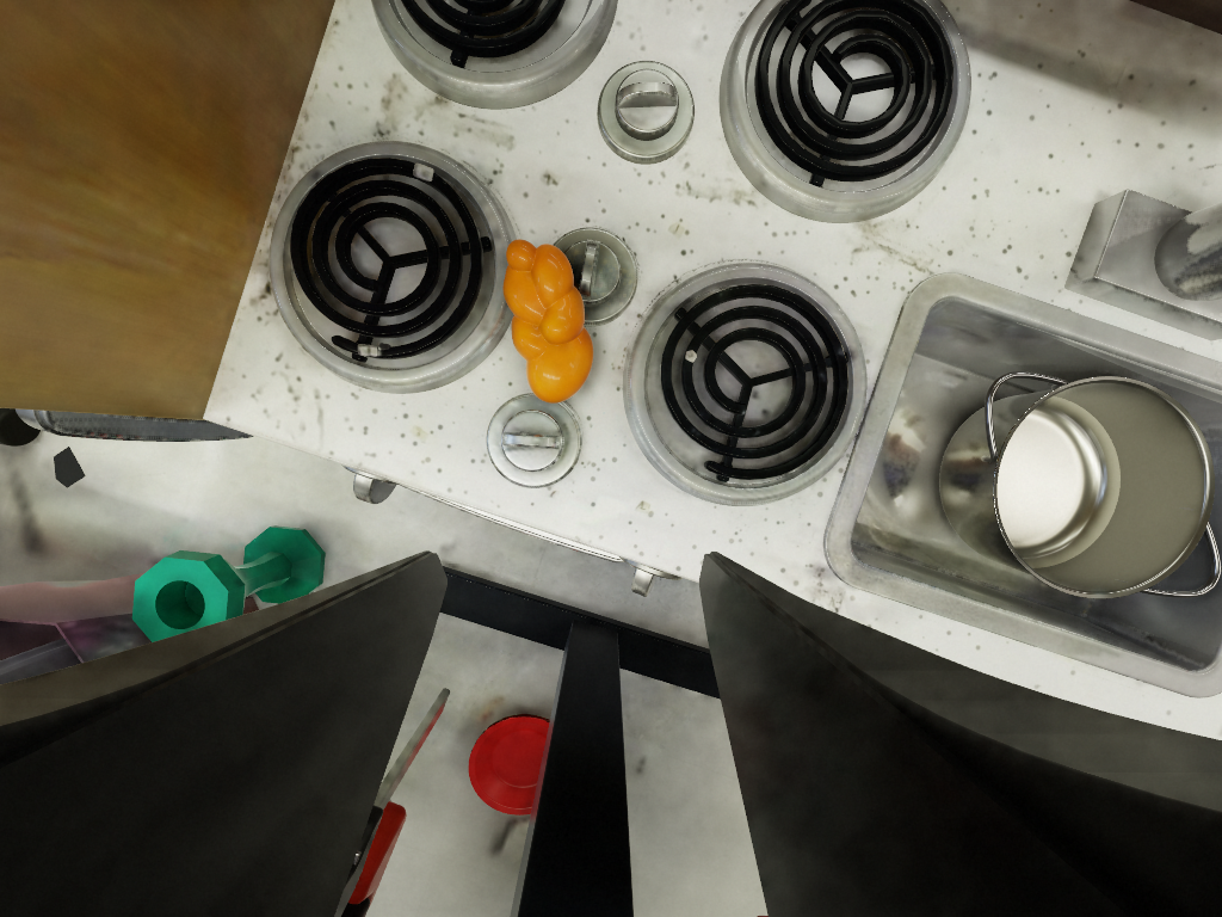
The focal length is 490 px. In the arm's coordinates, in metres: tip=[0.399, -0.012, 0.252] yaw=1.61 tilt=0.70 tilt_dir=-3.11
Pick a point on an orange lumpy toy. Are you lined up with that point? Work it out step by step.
Orange lumpy toy: pixel (550, 289)
Spot straight below the gripper: (592, 491)
Offset right in the image ≈ -0.020 m
Offset up in the image ≈ 0.103 m
Image right, in the arm's axes = (cos(yaw), sin(yaw)) = (cos(1.61), sin(1.61)) = (-0.039, 0.999)
Image up, in the arm's axes = (-sin(yaw), cos(yaw)) = (-0.999, -0.039)
Move = offset right × image right + offset up × image up = -0.020 × (-0.039, 0.999) + 0.103 × (-0.999, -0.039) = (-0.102, -0.024) m
Target = tip + move = (0.399, -0.012) + (-0.102, -0.024) = (0.297, -0.036) m
Distance to move = √((-0.102)² + (-0.024)²) = 0.105 m
Lined up (within 0.02 m)? 0.105 ≥ 0.02, so no
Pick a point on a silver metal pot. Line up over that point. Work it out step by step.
Silver metal pot: pixel (1069, 499)
Spot straight below the gripper: (592, 491)
Offset right in the image ≈ 0.333 m
Offset up in the image ≈ -0.012 m
Image right, in the arm's axes = (cos(yaw), sin(yaw)) = (cos(1.61), sin(1.61)) = (-0.039, 0.999)
Image up, in the arm's axes = (-sin(yaw), cos(yaw)) = (-0.999, -0.039)
Move = offset right × image right + offset up × image up = 0.333 × (-0.039, 0.999) + (-0.012) × (-0.999, -0.039) = (-0.001, 0.333) m
Target = tip + move = (0.399, -0.012) + (-0.001, 0.333) = (0.398, 0.321) m
Distance to move = √((-0.001)² + 0.333²) = 0.333 m
Lined up to begin with (within 0.02 m)? 0.333 ≥ 0.02, so no
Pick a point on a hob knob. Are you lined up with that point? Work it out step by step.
Hob knob: pixel (652, 110)
Spot straight below the gripper: (592, 491)
Offset right in the image ≈ 0.031 m
Offset up in the image ≈ 0.202 m
Image right, in the arm's axes = (cos(yaw), sin(yaw)) = (cos(1.61), sin(1.61)) = (-0.039, 0.999)
Image up, in the arm's axes = (-sin(yaw), cos(yaw)) = (-0.999, -0.039)
Move = offset right × image right + offset up × image up = 0.031 × (-0.039, 0.999) + 0.202 × (-0.999, -0.039) = (-0.203, 0.023) m
Target = tip + move = (0.399, -0.012) + (-0.203, 0.023) = (0.196, 0.011) m
Distance to move = √((-0.203)² + 0.023²) = 0.204 m
Lined up (within 0.02 m)? 0.204 ≥ 0.02, so no
